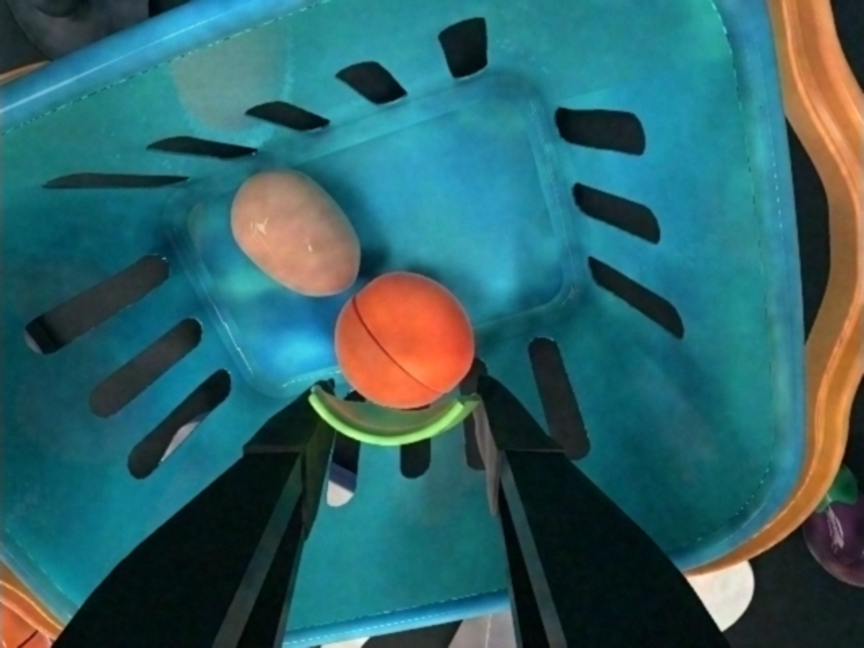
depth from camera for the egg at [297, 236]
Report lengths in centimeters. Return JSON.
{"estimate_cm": 21.2}
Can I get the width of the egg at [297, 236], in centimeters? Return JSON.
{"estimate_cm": 4.1}
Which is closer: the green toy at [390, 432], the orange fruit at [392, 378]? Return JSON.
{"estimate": "green toy"}
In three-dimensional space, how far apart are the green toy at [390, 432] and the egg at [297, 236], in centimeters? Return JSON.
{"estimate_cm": 13.9}
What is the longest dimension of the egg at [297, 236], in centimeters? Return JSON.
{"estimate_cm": 5.8}
